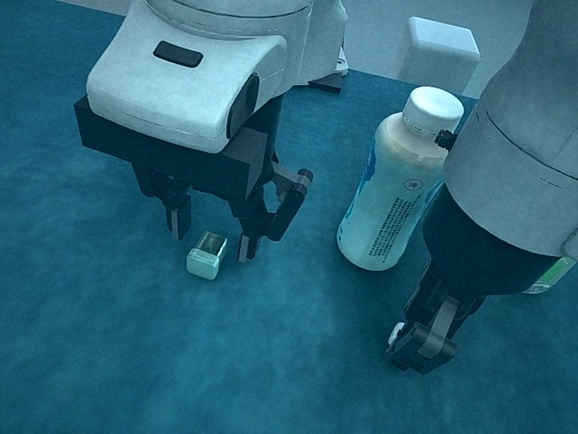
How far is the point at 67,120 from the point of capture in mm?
486

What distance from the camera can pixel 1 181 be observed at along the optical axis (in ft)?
1.358

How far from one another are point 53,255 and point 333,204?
0.270m

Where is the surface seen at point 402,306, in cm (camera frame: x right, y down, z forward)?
(10.2, 8.1, 39.7)

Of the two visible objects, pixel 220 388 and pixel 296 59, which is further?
pixel 220 388

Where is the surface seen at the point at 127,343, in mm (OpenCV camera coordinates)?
(-122, 95, 331)

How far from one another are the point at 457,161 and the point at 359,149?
321 millimetres

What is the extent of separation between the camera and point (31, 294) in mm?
344

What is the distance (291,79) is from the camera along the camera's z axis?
0.797 ft

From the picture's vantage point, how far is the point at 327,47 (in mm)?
599

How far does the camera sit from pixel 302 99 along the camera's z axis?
597mm

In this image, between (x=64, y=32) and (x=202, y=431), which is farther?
(x=64, y=32)

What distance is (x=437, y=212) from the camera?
256mm

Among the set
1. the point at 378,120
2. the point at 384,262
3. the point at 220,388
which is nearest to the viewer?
the point at 220,388

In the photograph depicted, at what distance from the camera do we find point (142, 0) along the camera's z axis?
0.211 m

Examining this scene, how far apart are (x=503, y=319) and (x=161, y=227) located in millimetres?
329

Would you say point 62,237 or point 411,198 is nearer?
point 411,198

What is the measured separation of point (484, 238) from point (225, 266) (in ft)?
0.756

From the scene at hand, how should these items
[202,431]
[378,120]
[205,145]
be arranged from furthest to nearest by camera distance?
[378,120], [202,431], [205,145]

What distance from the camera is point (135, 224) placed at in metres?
0.407

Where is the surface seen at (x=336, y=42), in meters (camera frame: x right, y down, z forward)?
(0.065, -0.239, 0.603)

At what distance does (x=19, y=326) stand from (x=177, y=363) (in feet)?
0.392

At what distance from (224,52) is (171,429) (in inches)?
9.61
